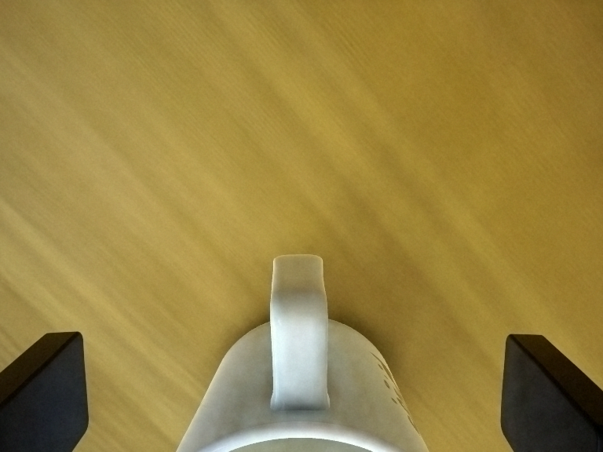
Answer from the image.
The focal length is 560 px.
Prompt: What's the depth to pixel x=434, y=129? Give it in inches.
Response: The depth is 8.4 inches.

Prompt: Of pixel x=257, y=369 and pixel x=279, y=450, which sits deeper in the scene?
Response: Pixel x=279, y=450 lies farther out.

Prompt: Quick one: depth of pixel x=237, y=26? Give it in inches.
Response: Somewhere near 8.0 inches.

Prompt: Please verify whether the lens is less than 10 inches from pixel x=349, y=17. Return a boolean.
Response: True

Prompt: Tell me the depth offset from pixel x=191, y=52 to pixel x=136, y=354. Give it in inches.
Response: Approximately 1.5 inches.

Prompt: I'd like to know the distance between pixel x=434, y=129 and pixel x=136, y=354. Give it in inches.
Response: approx 6.2 inches

